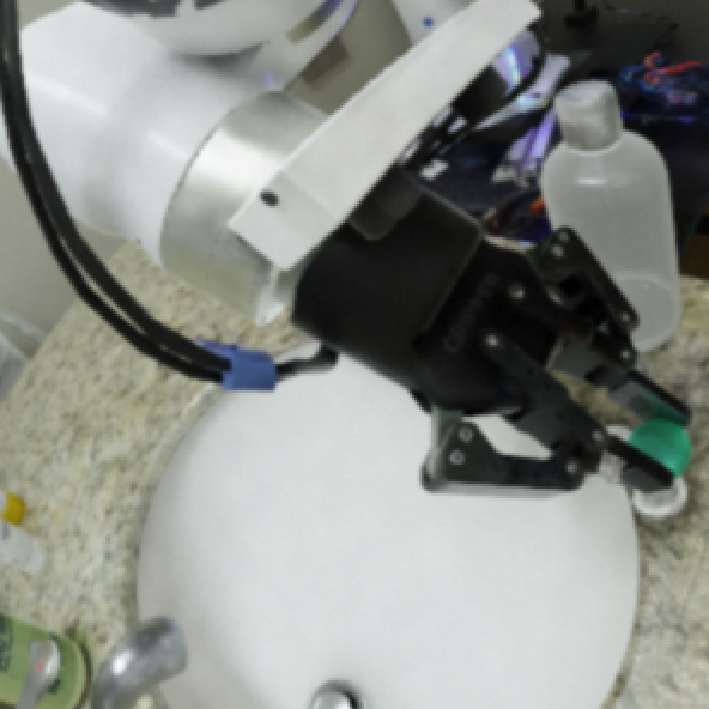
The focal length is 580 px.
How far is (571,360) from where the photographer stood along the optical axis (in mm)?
239

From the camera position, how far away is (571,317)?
226mm

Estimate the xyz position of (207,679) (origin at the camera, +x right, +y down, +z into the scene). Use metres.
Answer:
(-0.148, 0.276, 0.454)

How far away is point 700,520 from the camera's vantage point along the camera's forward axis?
0.239 meters

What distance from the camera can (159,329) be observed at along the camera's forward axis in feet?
0.573

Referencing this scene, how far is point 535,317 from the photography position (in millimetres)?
224

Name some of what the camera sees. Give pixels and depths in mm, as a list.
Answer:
- tap (140, 667): 270 mm

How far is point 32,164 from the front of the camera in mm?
140

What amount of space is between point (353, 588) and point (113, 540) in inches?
8.72

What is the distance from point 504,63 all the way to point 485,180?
0.157 meters

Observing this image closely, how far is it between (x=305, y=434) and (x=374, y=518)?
0.106 metres

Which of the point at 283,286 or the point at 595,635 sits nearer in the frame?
the point at 283,286

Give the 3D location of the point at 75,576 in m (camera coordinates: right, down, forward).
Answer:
(-0.269, 0.183, 0.471)

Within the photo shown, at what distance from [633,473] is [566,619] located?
7.17 inches

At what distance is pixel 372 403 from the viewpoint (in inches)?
20.66

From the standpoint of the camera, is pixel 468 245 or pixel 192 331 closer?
pixel 468 245

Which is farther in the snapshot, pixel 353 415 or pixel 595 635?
pixel 353 415

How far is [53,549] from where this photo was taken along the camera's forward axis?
0.516 meters
